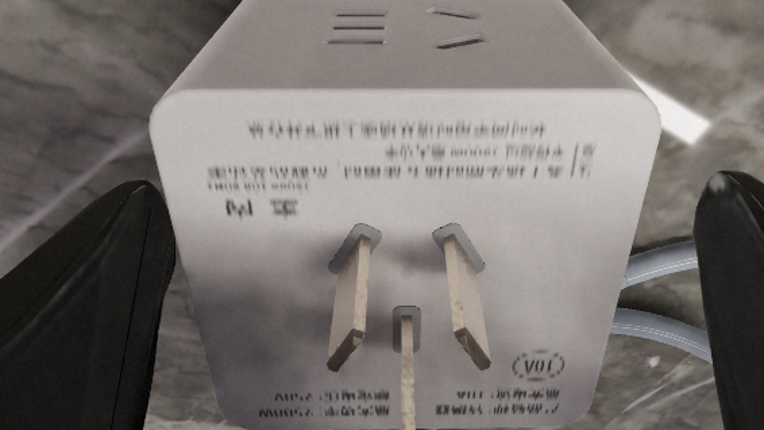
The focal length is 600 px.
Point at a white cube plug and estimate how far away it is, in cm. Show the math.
Pixel: (363, 157)
Endpoints: (166, 201), (643, 201)
Span in pixels = 643 - 166 = 477 px
Real span: about 5.9 cm
Depth = focal length * real span / span in pixels = 600 * 5.9 / 477 = 7.4 cm
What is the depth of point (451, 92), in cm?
6.7
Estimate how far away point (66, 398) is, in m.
0.068
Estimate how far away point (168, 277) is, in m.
0.096
